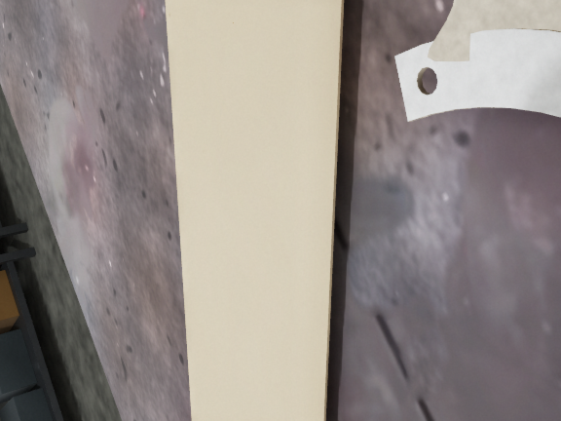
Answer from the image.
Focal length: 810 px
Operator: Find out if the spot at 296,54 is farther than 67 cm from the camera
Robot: No
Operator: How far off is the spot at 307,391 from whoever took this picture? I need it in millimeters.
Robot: I'd say 319 mm.
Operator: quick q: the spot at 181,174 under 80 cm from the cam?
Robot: Yes
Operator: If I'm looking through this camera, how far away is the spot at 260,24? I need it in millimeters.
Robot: Approximately 295 mm.
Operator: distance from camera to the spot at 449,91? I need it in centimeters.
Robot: Around 20.0 cm.
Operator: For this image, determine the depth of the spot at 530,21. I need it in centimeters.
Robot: Maybe 18.0 cm.
